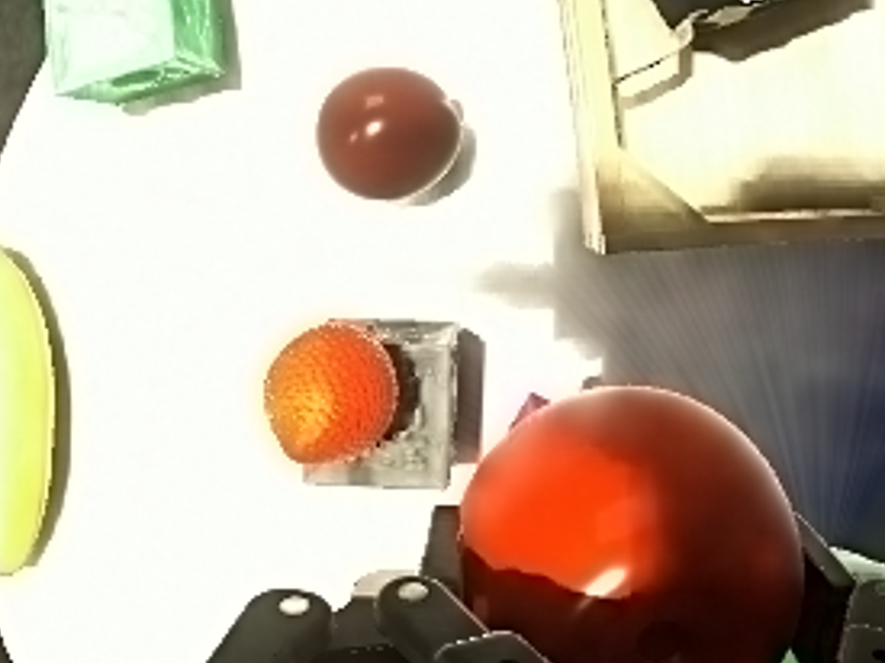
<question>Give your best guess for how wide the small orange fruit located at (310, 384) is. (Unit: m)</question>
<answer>Around 0.043 m.</answer>
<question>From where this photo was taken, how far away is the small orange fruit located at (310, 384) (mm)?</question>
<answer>Around 213 mm.</answer>
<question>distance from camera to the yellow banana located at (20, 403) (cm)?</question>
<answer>Around 28.5 cm.</answer>
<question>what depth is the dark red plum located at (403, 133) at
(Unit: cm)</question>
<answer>Around 23.5 cm.</answer>
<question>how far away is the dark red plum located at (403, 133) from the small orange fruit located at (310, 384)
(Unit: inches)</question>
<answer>Around 3.6 in.</answer>
